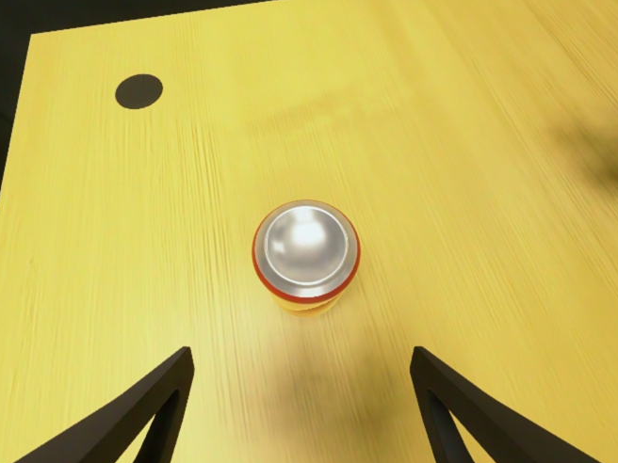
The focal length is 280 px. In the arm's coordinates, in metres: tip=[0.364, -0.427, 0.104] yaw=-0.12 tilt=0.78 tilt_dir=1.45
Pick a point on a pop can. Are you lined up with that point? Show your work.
Pop can: at (317, 267)
Going straight down, the gripper lands at: (300, 349)
Offset right in the picture: about 0.010 m
Offset up in the picture: about 0.044 m
Picture right, in the arm's axes = (cos(yaw), sin(yaw)) = (cos(-0.12), sin(-0.12)) = (0.993, -0.120)
Picture up, in the arm's axes = (-sin(yaw), cos(yaw)) = (0.120, 0.993)
Move = offset right * picture right + offset up * picture up = 0.010 * (0.993, -0.120) + 0.044 * (0.120, 0.993) = (0.015, 0.042) m
New position = tip + move = (0.364, -0.427) + (0.015, 0.042) = (0.379, -0.385) m
Distance to move = sqrt(0.015^2 + 0.042^2) = 0.045 m
Lined up (within 0.02 m)? 0.045 >= 0.02, so no
